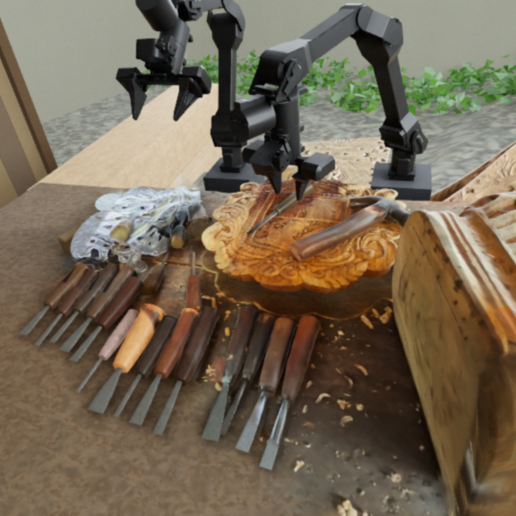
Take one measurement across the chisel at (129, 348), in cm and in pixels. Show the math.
True size ≈ 19.3 cm
Opposite edges: (92, 411), (156, 305)
Size in pixels = √((156 - 92)² + (411 - 305)²) = 124 px
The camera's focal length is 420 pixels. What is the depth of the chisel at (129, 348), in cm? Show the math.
Distance = focal length × true size / size in pixels = 420 × 19.3 / 124 = 65.4 cm
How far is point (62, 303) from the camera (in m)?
0.80
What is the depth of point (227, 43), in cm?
107.3
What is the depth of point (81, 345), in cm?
71.5
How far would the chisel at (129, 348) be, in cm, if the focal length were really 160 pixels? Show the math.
Distance = focal length × true size / size in pixels = 160 × 19.3 / 124 = 24.9 cm
